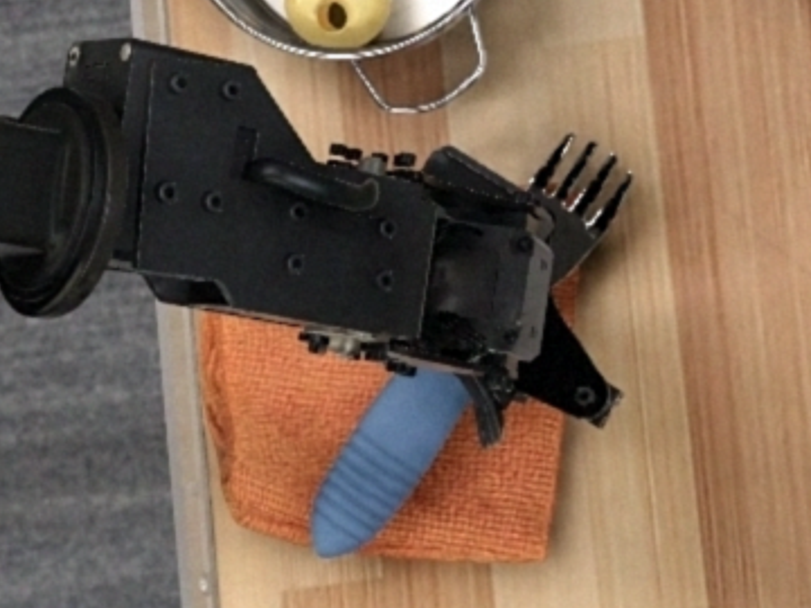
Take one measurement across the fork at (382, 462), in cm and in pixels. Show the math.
Physical size ≈ 2.2 cm
Opposite edges: (349, 441), (416, 484)
Size in the image = sqrt((416 - 349)^2 + (484 - 441)^2) = 80 px
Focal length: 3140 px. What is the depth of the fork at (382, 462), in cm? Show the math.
Distance = focal length * physical size / size in the image = 3140 * 2.2 / 80 = 86.4 cm
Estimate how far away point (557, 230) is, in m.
0.879
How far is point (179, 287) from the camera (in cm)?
69.6
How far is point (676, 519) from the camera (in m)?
0.876
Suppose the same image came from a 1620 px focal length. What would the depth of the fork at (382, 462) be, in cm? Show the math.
Distance = focal length * physical size / size in the image = 1620 * 2.2 / 80 = 44.6 cm
